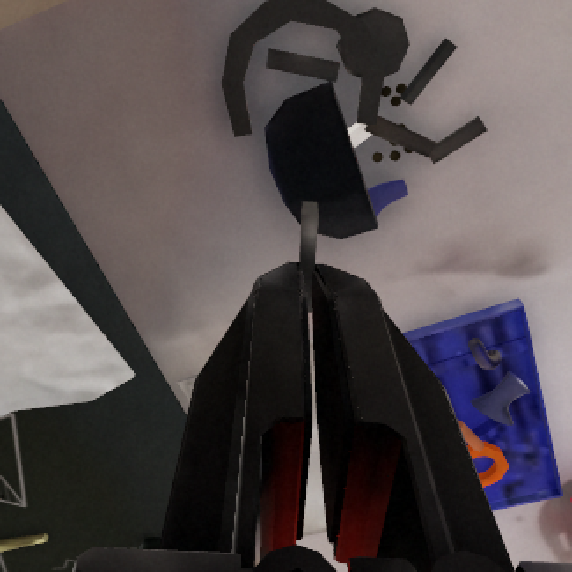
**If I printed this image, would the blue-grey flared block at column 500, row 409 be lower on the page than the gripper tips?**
Yes.

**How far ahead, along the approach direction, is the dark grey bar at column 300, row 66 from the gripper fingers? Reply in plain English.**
7.0 cm.

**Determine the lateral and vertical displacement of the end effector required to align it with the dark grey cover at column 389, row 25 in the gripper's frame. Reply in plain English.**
2.7 cm right and 4.5 cm up.

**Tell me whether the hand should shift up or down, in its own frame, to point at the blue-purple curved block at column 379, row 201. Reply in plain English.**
You'd move down.

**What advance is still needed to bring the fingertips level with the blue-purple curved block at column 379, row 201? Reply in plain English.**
The blue-purple curved block at column 379, row 201 is 6.3 cm ahead.

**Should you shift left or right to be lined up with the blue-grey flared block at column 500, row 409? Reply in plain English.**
From what I can see, right.

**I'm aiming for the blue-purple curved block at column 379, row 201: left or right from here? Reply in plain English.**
right

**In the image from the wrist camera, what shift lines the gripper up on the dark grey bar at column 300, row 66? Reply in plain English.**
Translate 0.0 cm left and 3.3 cm up.

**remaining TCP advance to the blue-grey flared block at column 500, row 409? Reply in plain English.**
Around 5.6 cm forward.

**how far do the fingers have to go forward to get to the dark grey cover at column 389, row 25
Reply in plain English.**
The dark grey cover at column 389, row 25: 6.9 cm.

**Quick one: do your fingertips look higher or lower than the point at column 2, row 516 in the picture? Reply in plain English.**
In the picture, the fingertips appear higher than the point at column 2, row 516.

